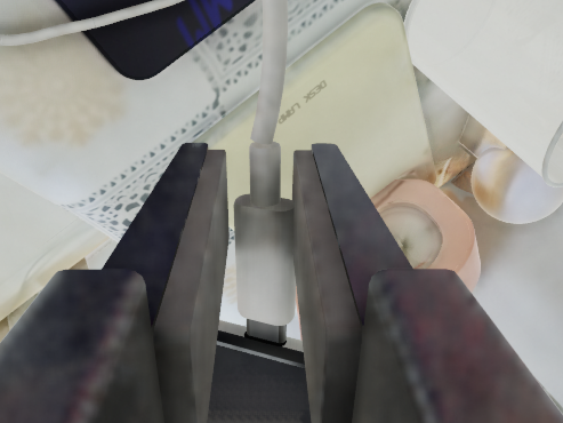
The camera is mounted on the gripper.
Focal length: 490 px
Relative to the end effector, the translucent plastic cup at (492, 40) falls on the right.
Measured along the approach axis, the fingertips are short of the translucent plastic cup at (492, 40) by 16 centimeters.
